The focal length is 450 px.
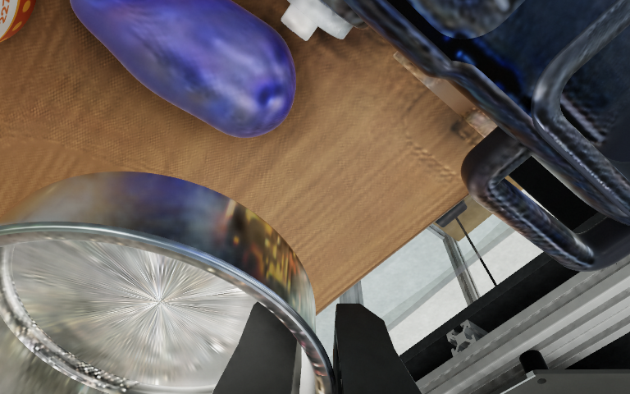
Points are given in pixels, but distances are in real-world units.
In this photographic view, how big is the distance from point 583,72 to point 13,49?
207 millimetres

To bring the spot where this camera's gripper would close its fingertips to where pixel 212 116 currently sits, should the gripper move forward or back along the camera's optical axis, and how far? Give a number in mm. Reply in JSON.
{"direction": "forward", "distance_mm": 22}

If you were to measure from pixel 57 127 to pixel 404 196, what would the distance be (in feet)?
0.491

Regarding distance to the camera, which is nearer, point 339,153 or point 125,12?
point 125,12

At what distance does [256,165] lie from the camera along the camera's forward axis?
19.3cm

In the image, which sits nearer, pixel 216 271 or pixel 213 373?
pixel 216 271

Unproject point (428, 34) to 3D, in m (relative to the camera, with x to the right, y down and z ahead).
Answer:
(0.031, -0.044, 0.121)

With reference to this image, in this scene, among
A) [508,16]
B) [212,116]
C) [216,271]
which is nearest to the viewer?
[216,271]

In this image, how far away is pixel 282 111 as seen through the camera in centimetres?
14.8

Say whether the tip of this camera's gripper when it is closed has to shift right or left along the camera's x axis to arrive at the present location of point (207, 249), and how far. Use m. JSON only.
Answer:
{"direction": "left", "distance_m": 0.022}

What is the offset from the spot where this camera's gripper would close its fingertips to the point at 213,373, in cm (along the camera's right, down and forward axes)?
(-3.4, 2.2, 2.6)

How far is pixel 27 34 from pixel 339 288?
0.174 meters

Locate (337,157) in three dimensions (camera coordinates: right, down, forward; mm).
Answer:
(10, -17, 191)

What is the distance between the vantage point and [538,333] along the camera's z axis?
0.842 ft

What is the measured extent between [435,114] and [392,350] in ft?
0.359

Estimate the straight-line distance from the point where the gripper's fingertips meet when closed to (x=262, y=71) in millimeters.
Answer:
76

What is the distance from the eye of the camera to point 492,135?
0.159 m

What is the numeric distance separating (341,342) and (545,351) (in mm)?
217

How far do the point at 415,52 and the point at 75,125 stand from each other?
13.9cm

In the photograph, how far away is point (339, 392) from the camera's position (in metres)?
0.090

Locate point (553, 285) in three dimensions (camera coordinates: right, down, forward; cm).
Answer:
(15.5, 5.7, 29.0)

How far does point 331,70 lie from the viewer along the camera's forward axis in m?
0.170

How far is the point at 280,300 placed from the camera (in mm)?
85

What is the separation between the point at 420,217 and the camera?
208 mm

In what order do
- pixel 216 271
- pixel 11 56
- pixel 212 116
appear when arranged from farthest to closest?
pixel 11 56
pixel 212 116
pixel 216 271

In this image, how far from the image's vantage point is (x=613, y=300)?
0.810ft

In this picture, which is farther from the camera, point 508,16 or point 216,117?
point 216,117
